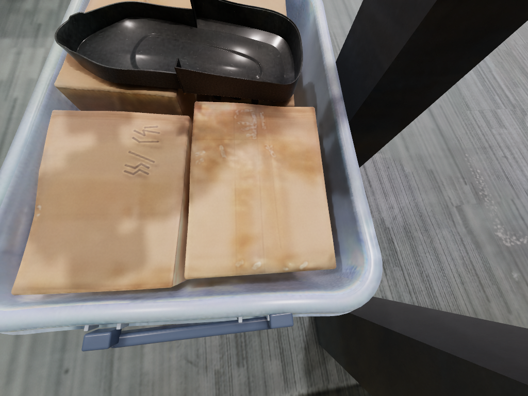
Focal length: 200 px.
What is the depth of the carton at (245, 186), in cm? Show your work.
Actual span: about 16.2 cm
Edge pixels: (189, 190), (324, 181)
Span in pixels = sqrt((324 - 189)^2 + (190 - 181)^2) = 135 px
Distance = focal length * actual span / span in pixels = 200 * 16.2 / 135 = 24.0 cm
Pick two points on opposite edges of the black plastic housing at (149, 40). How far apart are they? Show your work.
Actual span: about 33.7 cm
Edge pixels: (55, 32), (303, 55)
Span in pixels = sqrt((303 - 55)^2 + (55 - 32)^2) = 249 px
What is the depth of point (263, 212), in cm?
23.6
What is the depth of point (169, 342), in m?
0.631
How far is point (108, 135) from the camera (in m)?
0.248
